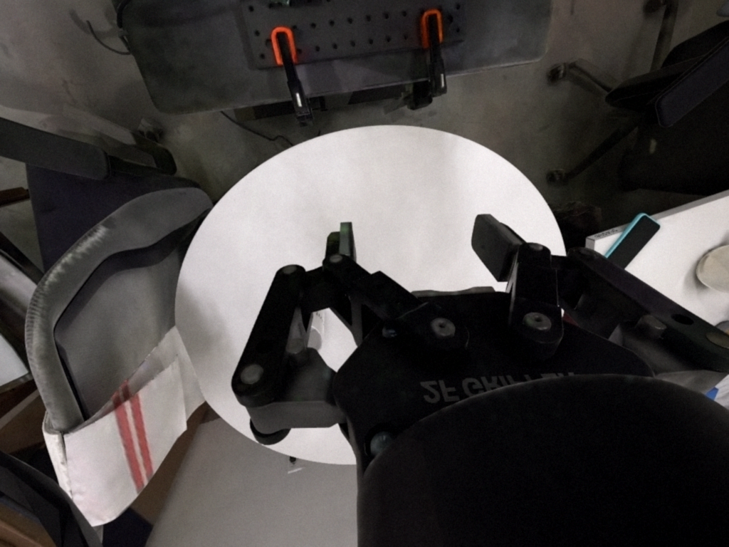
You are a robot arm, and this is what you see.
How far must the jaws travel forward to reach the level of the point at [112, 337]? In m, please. Looks like 0.137 m.
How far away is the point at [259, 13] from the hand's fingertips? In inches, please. I'd put it at 16.1 in.
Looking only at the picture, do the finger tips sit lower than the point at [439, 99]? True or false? True.
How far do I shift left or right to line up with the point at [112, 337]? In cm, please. 36.3 cm to the left.
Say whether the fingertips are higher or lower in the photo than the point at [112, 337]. In the photo, the fingertips appear higher than the point at [112, 337].
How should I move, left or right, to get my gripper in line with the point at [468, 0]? Right, as far as I can tell.
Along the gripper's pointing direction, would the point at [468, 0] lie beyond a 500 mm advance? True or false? false
